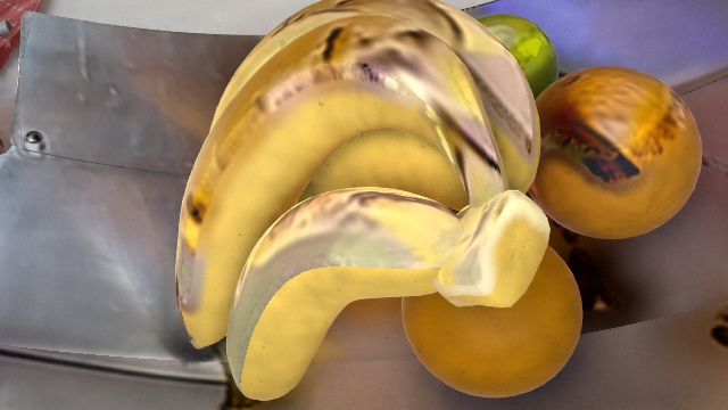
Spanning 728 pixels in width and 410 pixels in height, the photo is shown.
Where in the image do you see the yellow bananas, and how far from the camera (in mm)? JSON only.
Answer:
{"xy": [363, 152], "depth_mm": 238}

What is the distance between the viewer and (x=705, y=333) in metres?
0.243

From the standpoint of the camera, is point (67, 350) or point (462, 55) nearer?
point (462, 55)

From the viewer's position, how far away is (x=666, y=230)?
0.276 m

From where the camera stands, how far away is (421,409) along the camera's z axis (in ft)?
0.859

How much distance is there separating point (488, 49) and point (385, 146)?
1.81 inches

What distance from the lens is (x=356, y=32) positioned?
8.39 inches

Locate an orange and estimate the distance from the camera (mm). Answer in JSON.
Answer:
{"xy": [606, 171], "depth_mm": 243}

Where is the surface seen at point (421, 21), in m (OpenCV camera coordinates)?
(0.019, -0.061, 0.233)

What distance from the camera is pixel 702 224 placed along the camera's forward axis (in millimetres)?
270

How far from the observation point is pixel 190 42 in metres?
0.391

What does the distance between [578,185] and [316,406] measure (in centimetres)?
12.9

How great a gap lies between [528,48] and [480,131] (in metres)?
0.123

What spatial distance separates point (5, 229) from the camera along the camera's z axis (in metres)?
0.310

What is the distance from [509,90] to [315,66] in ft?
0.201

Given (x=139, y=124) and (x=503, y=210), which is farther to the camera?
(x=139, y=124)

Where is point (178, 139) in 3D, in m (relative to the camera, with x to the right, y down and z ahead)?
(-0.097, -0.034, 0.362)

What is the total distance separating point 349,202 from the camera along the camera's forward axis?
20.3 centimetres

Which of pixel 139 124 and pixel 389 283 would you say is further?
pixel 139 124
